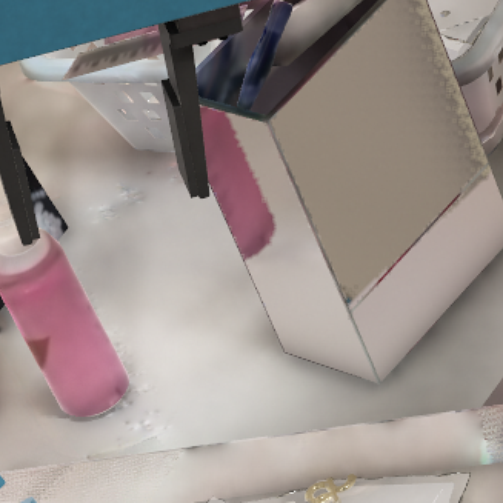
Give your best guess for how wide the pink pump bottle located at (80,386) is.
0.03 meters

At what distance from the camera does the white basket located at (480,96) appear?
1.68 meters

